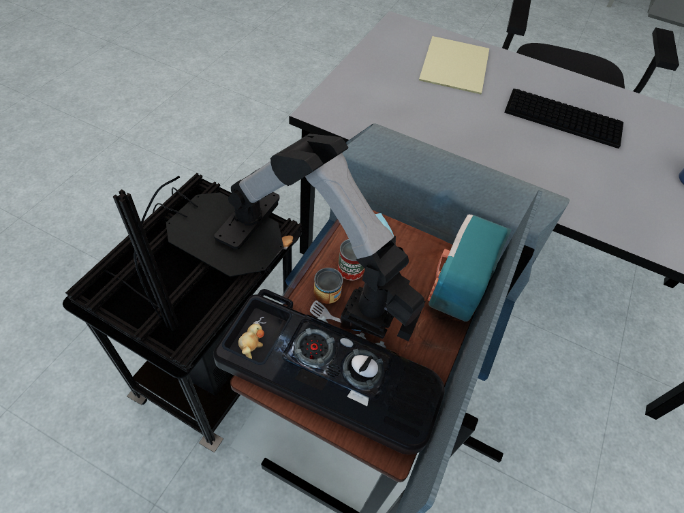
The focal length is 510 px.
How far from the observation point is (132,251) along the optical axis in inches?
49.78

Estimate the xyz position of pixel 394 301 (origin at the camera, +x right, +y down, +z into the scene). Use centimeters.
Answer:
(10.0, 8.5, 95.5)

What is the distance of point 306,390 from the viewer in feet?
3.297

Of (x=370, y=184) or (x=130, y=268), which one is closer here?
(x=130, y=268)

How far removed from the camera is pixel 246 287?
3.899 ft

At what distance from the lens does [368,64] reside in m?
1.717

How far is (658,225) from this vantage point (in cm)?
136.9

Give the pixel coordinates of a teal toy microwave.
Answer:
(478, 240)

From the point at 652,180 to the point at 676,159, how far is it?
0.154 metres

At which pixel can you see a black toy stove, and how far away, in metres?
(399, 422), 0.979 metres

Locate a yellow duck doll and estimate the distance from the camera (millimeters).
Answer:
[254, 334], 1072 millimeters

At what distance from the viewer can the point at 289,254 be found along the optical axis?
4.648ft

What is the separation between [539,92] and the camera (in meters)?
1.696

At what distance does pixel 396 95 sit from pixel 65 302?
3.685 ft

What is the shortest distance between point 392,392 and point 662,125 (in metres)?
1.324

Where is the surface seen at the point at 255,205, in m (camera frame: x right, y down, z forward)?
(-0.207, -0.122, 1.210)

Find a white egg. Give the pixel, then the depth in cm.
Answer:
[370, 368], 100.3 cm

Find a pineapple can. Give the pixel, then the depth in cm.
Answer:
[331,285], 115.0 cm

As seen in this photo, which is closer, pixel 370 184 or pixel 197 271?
pixel 197 271

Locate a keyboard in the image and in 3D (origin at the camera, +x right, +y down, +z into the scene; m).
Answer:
[580, 122], at (0.743, -0.416, 1.581)

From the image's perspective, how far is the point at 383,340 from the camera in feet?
3.712

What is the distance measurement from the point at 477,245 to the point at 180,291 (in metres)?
0.680
